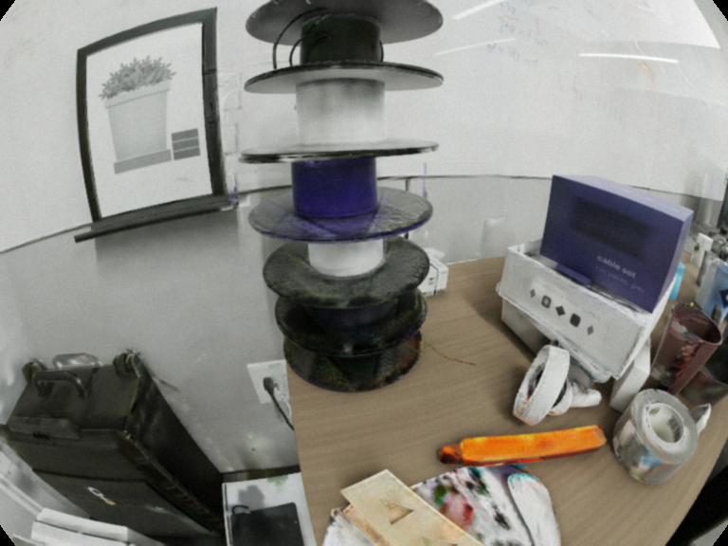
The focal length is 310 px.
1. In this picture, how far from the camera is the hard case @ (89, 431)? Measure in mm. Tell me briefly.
About 351 mm.
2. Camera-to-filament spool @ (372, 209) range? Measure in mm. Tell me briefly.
307 mm or so.
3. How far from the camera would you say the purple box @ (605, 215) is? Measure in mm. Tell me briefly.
Its depth is about 261 mm.
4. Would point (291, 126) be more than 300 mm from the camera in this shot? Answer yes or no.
yes
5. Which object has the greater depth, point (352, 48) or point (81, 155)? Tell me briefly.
Point (81, 155) is farther.
